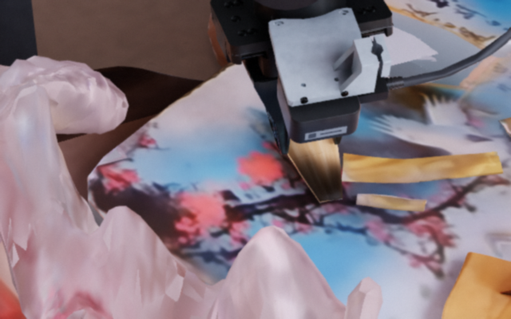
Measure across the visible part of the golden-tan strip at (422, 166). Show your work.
Physical size ≈ 10.3 cm
Edge pixels: (342, 168), (501, 166)
Apparent size = √((501 - 342)² + (168 - 166)²) = 159 px
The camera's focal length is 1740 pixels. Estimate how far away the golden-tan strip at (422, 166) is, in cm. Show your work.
Distance from the camera = focal length × physical size / apparent size = 1740 × 10.3 / 159 = 112.7 cm
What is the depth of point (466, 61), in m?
1.028
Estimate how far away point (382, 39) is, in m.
0.991
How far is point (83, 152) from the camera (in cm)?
117.5
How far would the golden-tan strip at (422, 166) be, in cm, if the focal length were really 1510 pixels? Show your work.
Distance from the camera = focal length × physical size / apparent size = 1510 × 10.3 / 159 = 97.8 cm
